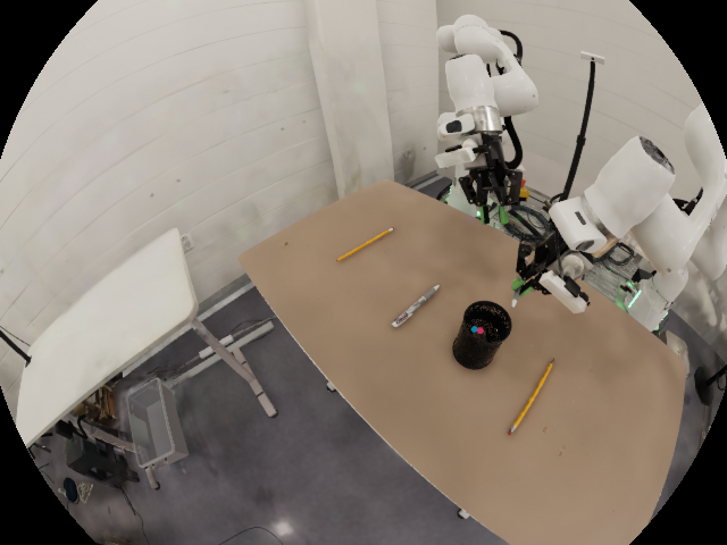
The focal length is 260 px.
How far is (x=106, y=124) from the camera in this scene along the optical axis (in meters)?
0.725

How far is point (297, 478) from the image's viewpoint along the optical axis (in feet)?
3.120

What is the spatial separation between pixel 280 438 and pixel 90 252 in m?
1.553

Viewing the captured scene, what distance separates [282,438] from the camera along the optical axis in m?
1.099

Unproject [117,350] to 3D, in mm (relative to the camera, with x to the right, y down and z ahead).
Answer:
(-705, 223, 491)

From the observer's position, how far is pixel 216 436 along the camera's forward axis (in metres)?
1.088

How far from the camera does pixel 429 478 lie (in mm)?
299

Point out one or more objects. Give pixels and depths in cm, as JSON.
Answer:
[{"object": "box", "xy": [161, 430], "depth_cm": 106.7}, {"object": "black mesh pen holder", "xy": [471, 353], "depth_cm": 38.7}]

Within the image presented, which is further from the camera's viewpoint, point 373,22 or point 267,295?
point 373,22

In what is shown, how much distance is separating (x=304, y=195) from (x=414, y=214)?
1.377 metres

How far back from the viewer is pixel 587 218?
25.0 cm

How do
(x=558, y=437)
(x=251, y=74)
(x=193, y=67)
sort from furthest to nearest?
(x=251, y=74) > (x=193, y=67) > (x=558, y=437)

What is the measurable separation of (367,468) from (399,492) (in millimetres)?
191

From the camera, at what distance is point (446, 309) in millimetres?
517

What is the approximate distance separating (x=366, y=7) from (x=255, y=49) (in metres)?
0.821

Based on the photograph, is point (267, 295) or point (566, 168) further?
point (566, 168)

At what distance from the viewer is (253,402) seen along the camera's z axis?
124.3 centimetres

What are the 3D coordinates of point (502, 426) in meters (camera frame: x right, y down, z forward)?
(0.228, 0.253, 0.336)
